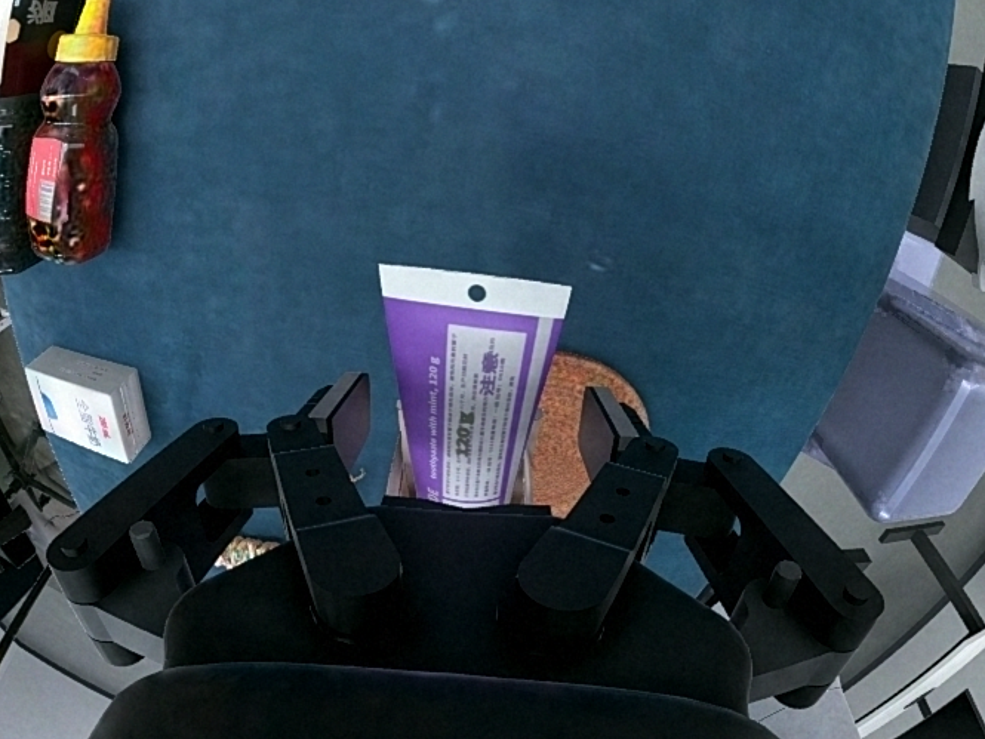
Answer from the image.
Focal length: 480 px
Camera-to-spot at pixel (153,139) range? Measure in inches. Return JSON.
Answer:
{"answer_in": 8.7}
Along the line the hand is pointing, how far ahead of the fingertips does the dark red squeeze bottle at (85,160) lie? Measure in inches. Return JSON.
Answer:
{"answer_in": 2.6}
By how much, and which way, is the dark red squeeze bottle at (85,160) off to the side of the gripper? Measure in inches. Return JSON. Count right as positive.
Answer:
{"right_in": -8.7}
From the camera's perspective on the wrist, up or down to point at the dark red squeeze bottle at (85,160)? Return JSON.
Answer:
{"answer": "up"}
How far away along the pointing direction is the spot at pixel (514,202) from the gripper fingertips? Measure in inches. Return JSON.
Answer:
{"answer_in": 4.7}
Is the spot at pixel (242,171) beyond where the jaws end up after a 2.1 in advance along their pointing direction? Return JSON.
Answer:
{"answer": true}
